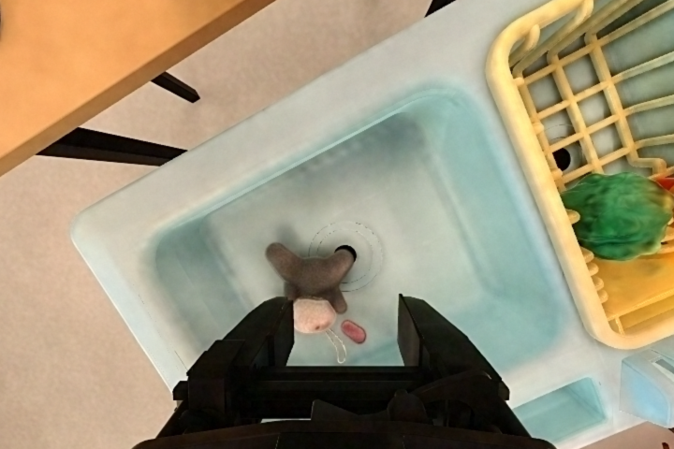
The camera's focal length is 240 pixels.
- wrist image vertical delta from the gripper's centerline to the green broccoli toy: up by 4.7 cm
- the gray plush mouse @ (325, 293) left/right of gripper: left
- gripper-frame offset to point (75, 72): left by 25.5 cm, up by 17.0 cm, forward by 13.6 cm
